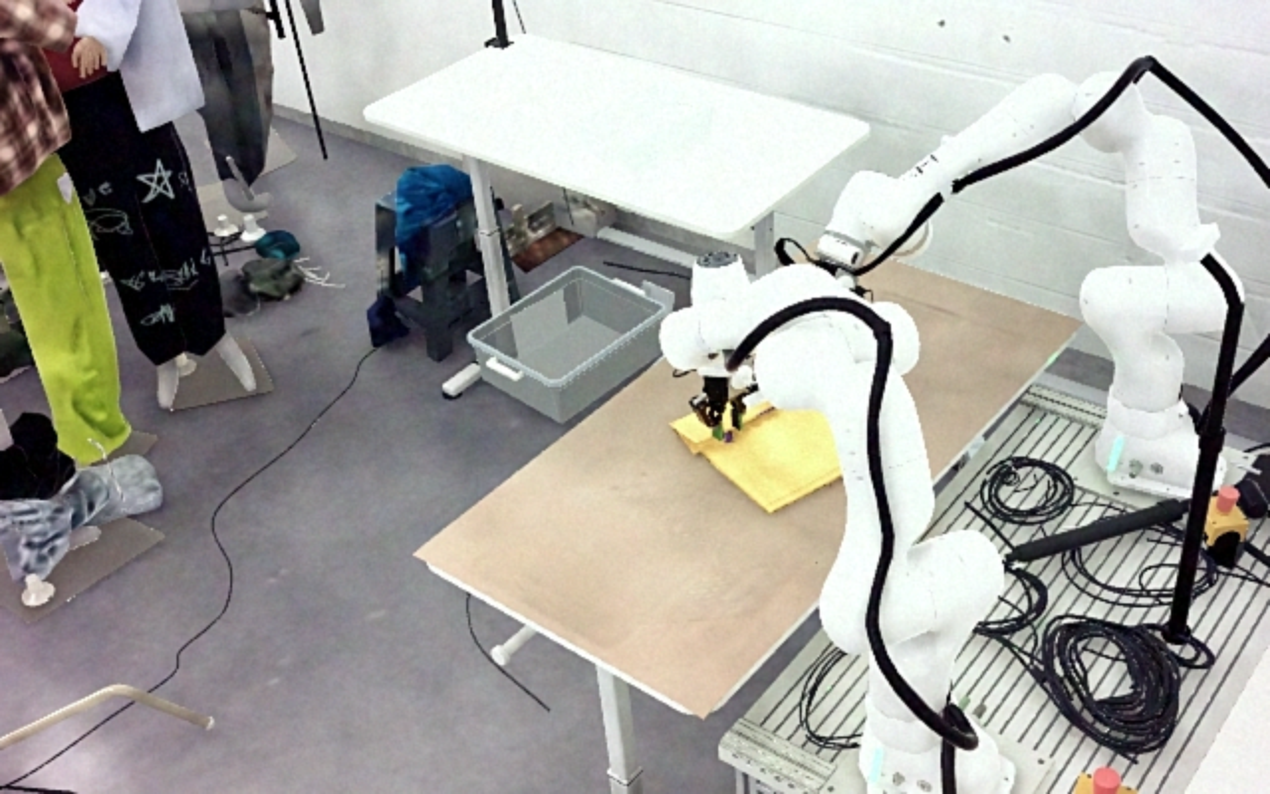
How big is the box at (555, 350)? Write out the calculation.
Actual size: about 51.4 cm
Endpoints: (499, 388), (644, 292)
Apparent size = sqrt((644 - 499)^2 + (388 - 292)^2) = 174 px
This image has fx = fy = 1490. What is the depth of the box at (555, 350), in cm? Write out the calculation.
Distance from the camera = focal length * actual size / apparent size = 1490 * 51.4 / 174 = 440.1 cm
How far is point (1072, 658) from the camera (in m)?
2.309
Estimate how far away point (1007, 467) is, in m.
2.710
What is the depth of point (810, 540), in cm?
240.2
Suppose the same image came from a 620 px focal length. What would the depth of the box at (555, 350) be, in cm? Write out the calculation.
Distance from the camera = focal length * actual size / apparent size = 620 * 51.4 / 174 = 183.1 cm
